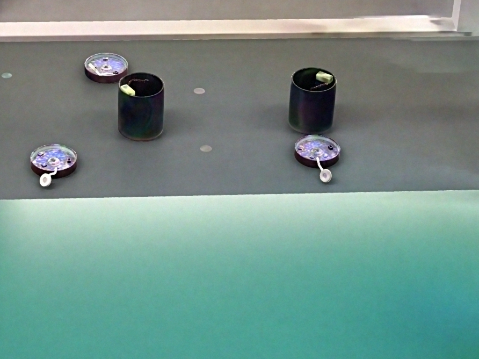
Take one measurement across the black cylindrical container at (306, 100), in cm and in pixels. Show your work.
Actual size ≈ 6.1 cm
Endpoints: (289, 99), (334, 103)
Size in the image = sqrt((334 - 289)^2 + (103 - 99)^2) = 45 px
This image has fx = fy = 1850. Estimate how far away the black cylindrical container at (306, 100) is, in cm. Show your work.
Distance from the camera = focal length * actual size / size in the image = 1850 * 6.1 / 45 = 250.8 cm
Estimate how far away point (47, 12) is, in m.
2.731
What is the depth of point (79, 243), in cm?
229.0
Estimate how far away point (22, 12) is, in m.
2.727
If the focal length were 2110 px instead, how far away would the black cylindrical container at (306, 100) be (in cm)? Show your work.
Distance from the camera = focal length * actual size / size in the image = 2110 * 6.1 / 45 = 286.0 cm
